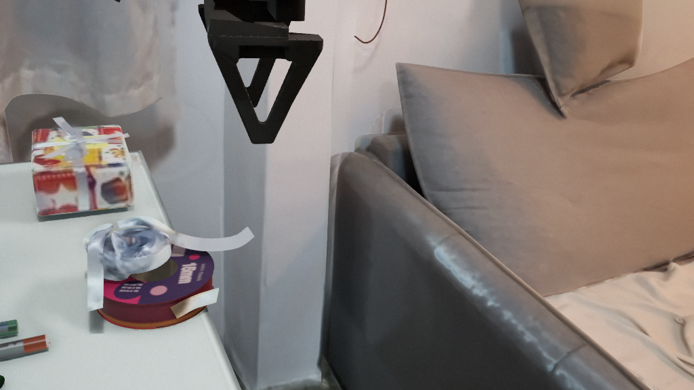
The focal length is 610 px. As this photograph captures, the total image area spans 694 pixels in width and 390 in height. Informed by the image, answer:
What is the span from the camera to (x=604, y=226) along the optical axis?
3.919 ft

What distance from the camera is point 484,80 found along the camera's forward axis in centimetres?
122.8

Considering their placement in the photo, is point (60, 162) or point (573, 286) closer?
point (60, 162)

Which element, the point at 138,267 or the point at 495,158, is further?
the point at 495,158

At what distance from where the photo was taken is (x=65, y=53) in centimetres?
103.7

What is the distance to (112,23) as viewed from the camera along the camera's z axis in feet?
3.31

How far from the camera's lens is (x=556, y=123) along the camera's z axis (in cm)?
124.8

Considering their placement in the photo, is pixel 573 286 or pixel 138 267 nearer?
pixel 138 267

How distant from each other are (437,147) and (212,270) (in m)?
0.75

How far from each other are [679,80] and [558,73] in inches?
15.82

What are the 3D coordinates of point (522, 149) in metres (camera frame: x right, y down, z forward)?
(0.347, -0.089, 1.199)

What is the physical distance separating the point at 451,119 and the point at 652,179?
47.7 cm

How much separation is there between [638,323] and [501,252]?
0.838 ft

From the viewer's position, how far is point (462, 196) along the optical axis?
113.0cm

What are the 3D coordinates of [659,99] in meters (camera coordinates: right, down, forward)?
(0.718, -0.221, 1.398)

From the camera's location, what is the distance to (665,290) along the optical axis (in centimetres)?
114.6

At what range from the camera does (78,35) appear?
1036mm
